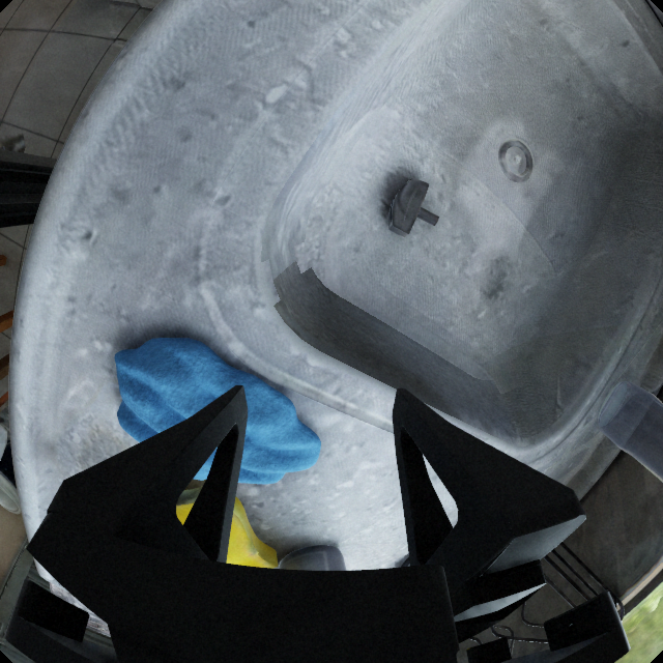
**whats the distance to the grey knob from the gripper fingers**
About 16.3 cm

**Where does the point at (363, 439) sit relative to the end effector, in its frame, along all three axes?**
Right: 2.4 cm, down: 7.2 cm, forward: 4.3 cm

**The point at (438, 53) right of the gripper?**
Yes

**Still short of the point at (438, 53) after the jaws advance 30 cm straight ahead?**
No

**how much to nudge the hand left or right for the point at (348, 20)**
Right: 1.4 cm

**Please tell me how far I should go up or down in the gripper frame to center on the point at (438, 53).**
Up: 19.8 cm

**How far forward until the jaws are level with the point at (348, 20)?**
About 8.1 cm

